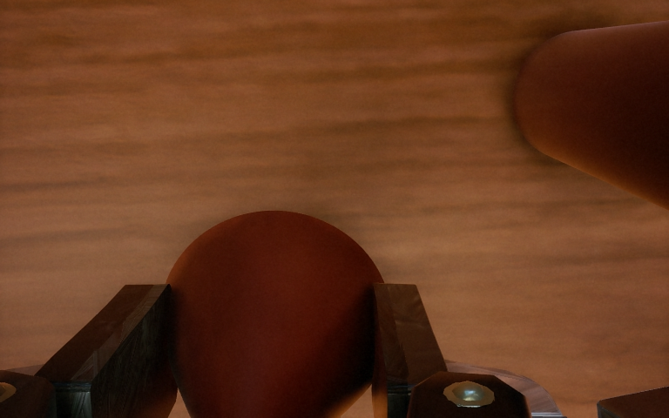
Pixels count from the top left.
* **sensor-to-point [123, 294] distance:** 0.101 meters
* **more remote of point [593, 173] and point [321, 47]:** Point [321, 47]
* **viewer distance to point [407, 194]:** 0.144 meters
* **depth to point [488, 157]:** 0.143 meters
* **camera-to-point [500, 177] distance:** 0.144 meters
